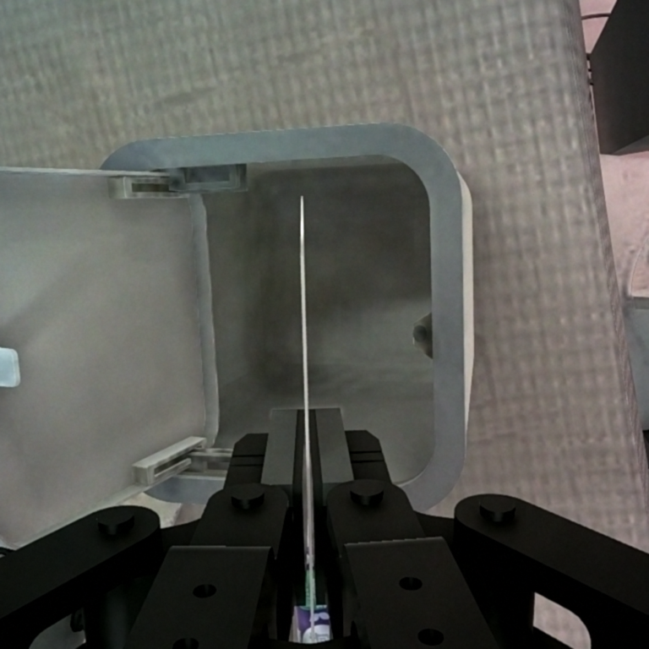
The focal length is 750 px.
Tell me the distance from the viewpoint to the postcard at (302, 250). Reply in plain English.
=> The postcard at (302, 250) is at a depth of 12.4 centimetres.
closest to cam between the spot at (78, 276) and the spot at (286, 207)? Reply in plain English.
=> Between the spot at (78, 276) and the spot at (286, 207), the lens is nearest to the spot at (78, 276).
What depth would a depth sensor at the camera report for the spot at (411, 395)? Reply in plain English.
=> The picture puts the spot at (411, 395) at a depth of 41.8 centimetres.
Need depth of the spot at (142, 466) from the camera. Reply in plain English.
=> The spot at (142, 466) has a depth from the camera of 27.7 centimetres.
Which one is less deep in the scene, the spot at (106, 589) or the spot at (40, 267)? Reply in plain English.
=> In this photo, of the spot at (106, 589) and the spot at (40, 267), the one closer to the camera is the spot at (106, 589).
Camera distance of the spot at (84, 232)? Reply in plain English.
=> In camera coordinates, the spot at (84, 232) has a depth of 25.4 centimetres.
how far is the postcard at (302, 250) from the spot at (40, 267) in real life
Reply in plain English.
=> The distance separating the spot at (40, 267) and the postcard at (302, 250) is roughly 14.2 centimetres.
